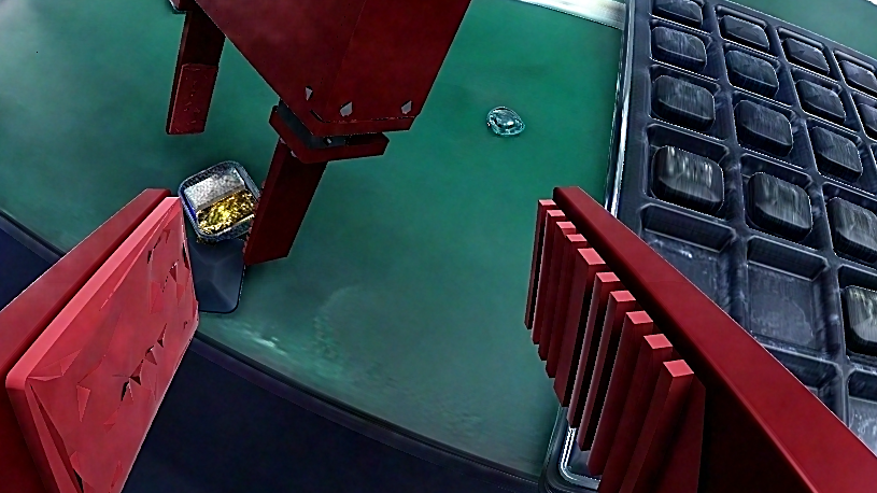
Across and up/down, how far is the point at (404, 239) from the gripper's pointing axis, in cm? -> The sideways and vertical offset from the gripper's axis to the point at (404, 239) is 1.7 centimetres to the right and 7.9 centimetres down.
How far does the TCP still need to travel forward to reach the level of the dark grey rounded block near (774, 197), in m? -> That'd be 0.166 metres.
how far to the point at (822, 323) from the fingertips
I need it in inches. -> About 10.6 inches from the point at (822, 323).
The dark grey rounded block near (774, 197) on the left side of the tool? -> nope
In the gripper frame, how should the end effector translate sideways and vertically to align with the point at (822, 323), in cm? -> In the gripper's frame, pointing the fingers straight at the point at (822, 323) calls for a shift of 22.6 centimetres to the right and 10.2 centimetres down.
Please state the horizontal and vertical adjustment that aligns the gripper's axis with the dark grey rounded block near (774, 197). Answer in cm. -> Move the gripper 22.5 centimetres to the right and 5.6 centimetres down.
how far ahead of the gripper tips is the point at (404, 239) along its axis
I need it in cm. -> That'd be 18.3 centimetres.
